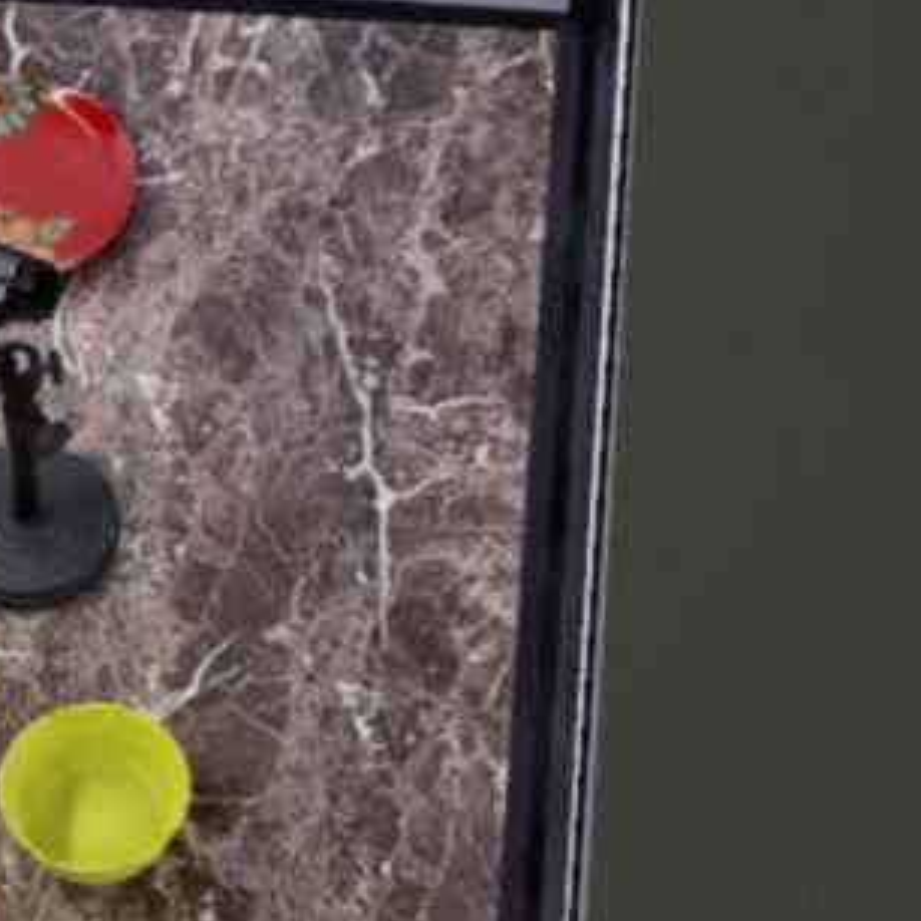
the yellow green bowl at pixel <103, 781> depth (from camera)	4.32m
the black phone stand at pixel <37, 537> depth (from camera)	4.39m
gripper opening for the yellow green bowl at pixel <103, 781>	0.11m
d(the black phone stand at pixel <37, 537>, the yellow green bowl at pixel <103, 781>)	0.17m
